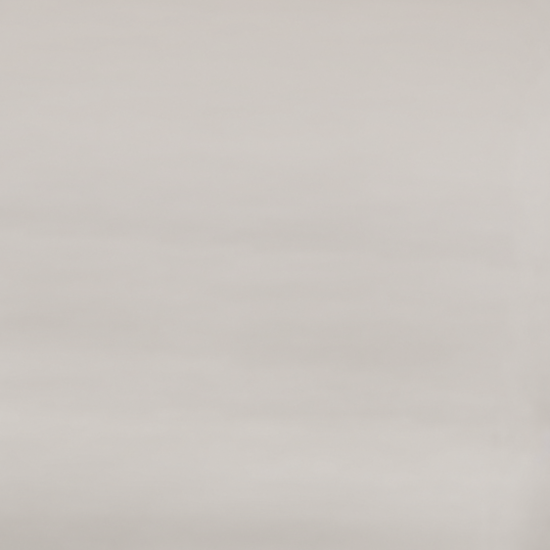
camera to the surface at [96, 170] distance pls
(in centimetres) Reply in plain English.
From where the picture was taken, the surface at [96, 170] is about 8.6 cm away.
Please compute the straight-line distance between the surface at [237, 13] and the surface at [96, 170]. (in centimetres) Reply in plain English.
Measured point to point, the surface at [237, 13] and the surface at [96, 170] are 1.4 cm apart.
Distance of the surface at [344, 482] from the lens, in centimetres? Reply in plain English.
The distance from the camera to the surface at [344, 482] comes out to 9.5 cm.
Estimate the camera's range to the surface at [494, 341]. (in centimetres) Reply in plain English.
From the look of it, the surface at [494, 341] is 8.8 cm from the camera.
